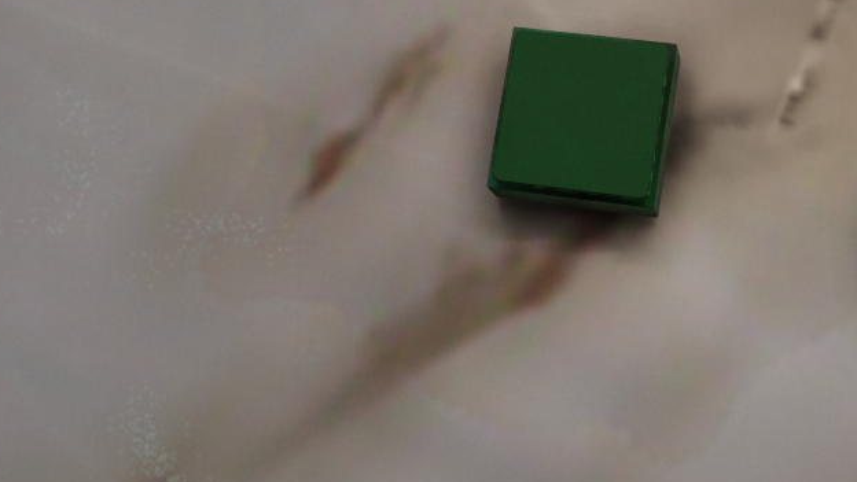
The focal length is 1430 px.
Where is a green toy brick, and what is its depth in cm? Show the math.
Location: (555, 100)
Edge pixels: (571, 207), (596, 35)
Apparent size = sqrt((596 - 571)^2 + (207 - 35)^2) = 174 px
Real size: about 3.3 cm
Depth = focal length * real size / apparent size = 1430 * 3.3 / 174 = 27.1 cm
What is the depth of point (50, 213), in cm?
29.0
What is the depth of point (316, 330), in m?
0.28
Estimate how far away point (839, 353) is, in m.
0.26
